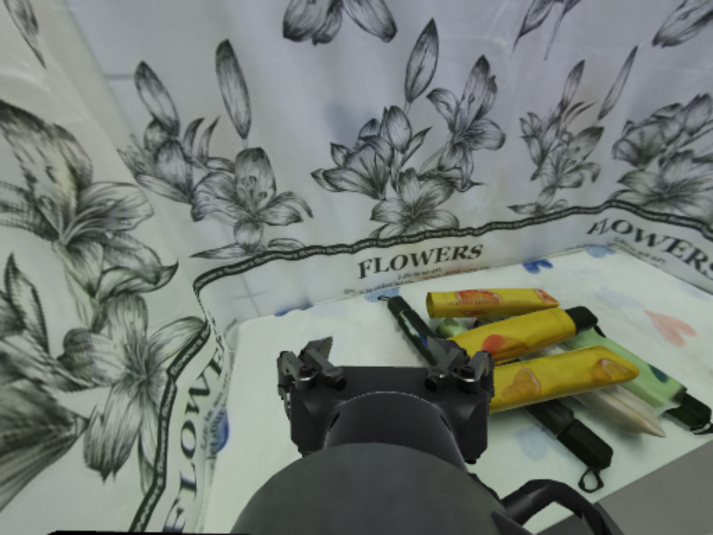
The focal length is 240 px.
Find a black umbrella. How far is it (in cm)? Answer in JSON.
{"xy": [585, 323], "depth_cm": 38.0}
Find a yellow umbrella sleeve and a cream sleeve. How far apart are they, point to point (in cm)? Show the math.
Yellow umbrella sleeve: pixel (454, 307), depth ≈ 41.3 cm
Cream sleeve: pixel (638, 415), depth ≈ 30.6 cm
Difference in the image plane ≈ 22.4 cm
Depth difference = 41.3 - 30.6 = 10.7 cm
Distance = sqrt(difference in the image plane^2 + depth difference^2) = sqrt(22.4^2 + 10.7^2) = 24.8 cm
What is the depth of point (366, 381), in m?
0.123
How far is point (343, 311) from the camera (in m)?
0.533
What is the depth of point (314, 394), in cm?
11.0
